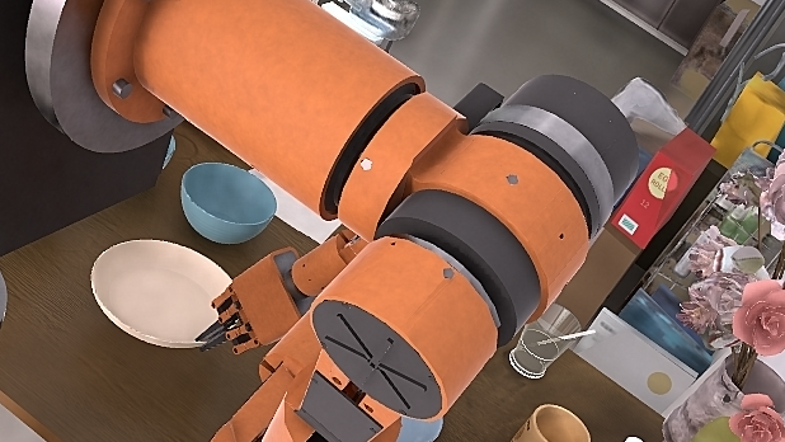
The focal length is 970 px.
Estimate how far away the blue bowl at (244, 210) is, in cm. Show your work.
Real size ≈ 14.2 cm
Edges: (181, 203), (276, 203)
Size in the image = 276 - 181 = 95 px
Distance = focal length * real size / size in the image = 970 * 14.2 / 95 = 145.0 cm
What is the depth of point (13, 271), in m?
1.24
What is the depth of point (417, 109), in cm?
43.2
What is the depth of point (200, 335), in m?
1.18
